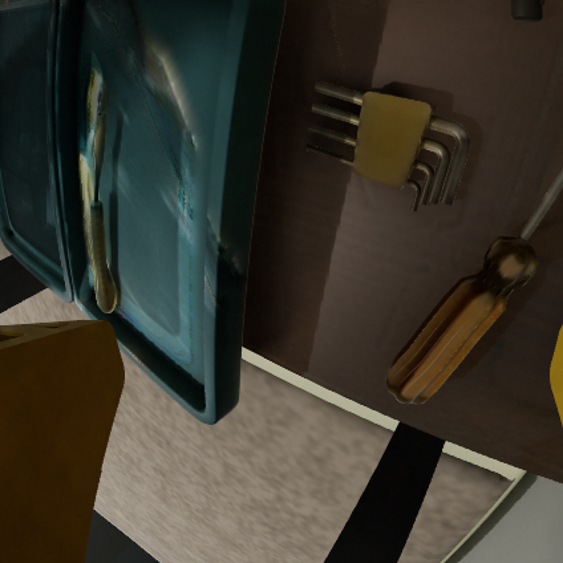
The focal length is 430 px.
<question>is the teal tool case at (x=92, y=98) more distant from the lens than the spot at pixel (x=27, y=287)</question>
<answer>nope</answer>
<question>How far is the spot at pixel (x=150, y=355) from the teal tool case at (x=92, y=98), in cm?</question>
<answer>14.2 cm</answer>
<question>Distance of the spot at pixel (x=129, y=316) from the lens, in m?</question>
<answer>I'd say 0.246 m.</answer>
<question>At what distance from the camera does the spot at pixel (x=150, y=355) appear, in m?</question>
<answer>It's about 0.235 m away.</answer>
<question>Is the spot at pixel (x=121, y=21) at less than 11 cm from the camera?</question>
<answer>nope</answer>
